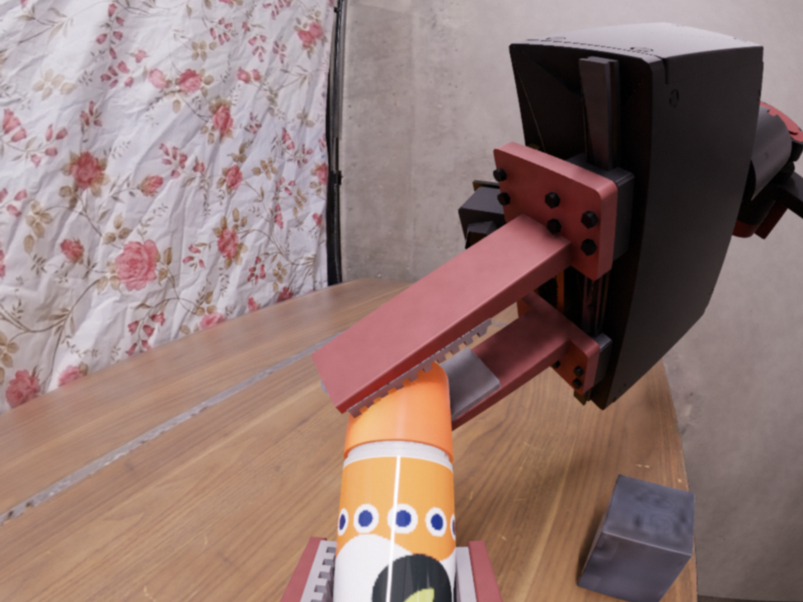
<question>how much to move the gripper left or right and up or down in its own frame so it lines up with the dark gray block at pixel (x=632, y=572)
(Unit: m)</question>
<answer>0.118 meters to the right and 0.084 meters down</answer>
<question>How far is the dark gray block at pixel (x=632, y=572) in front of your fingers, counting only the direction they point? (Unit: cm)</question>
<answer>5.9 centimeters</answer>
